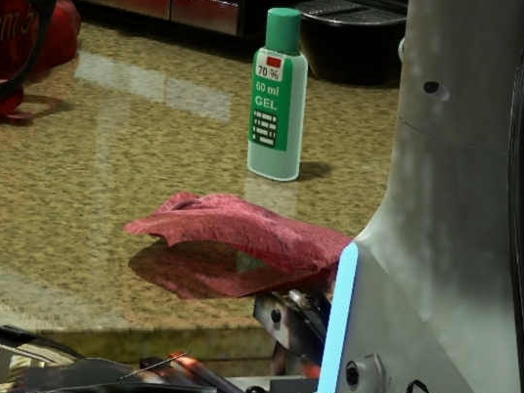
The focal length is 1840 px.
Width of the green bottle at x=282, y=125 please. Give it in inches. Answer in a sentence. That'd be about 1.5 inches.
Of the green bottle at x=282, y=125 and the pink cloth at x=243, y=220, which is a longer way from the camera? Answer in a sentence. The green bottle, it's more distant.
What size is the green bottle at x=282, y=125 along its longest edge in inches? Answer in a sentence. I'd say 3.5 inches.
